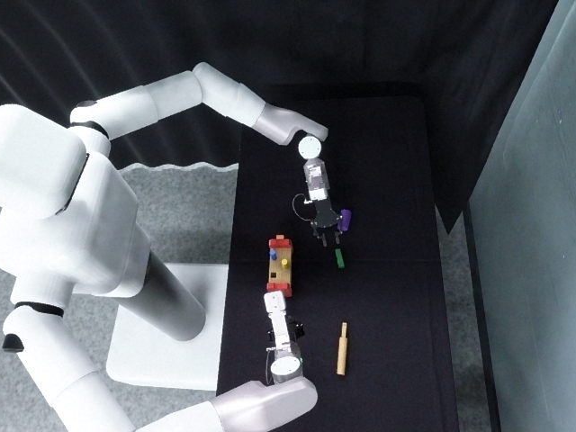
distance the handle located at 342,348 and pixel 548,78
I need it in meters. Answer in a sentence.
The distance from the handle located at 342,348 to pixel 548,78 is 0.92 m.

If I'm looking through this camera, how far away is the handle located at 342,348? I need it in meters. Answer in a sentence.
Along the camera's viewing axis, the handle located at 342,348 is 1.15 m out.

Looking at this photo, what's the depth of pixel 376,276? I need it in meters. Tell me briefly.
Pixel 376,276 lies at roughly 1.24 m from the camera.

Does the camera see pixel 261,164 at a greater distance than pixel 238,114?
yes

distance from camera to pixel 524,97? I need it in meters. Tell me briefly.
The camera's distance to pixel 524,97 comes out to 1.41 m.

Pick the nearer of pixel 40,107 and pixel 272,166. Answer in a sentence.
The nearer to the camera, of pixel 40,107 and pixel 272,166, is pixel 272,166.

